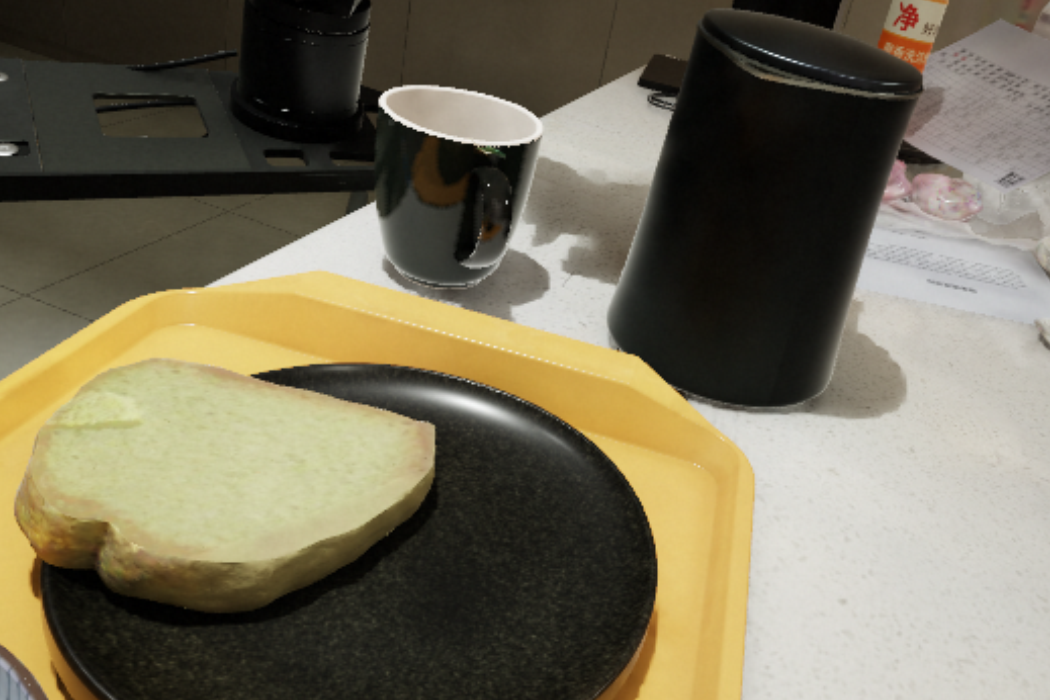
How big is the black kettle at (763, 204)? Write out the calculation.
True size ≈ 19.7 cm
Edge pixels: (703, 398), (819, 26)
Size in the image = √((819 − 703)² + (398 − 26)²) = 390 px
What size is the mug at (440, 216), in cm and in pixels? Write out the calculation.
True size ≈ 12.1 cm
Edge pixels: (426, 287), (466, 91)
Size in the image = √((466 − 426)² + (287 − 91)²) = 200 px
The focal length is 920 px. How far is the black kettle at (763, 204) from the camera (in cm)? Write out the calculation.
Distance = focal length × true size ÷ size in the image = 920 × 19.7 ÷ 390 = 46.5 cm
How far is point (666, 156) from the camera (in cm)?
48.3
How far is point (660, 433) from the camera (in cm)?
43.7
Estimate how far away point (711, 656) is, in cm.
32.4
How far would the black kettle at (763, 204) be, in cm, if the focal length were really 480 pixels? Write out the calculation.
Distance = focal length × true size ÷ size in the image = 480 × 19.7 ÷ 390 = 24.2 cm
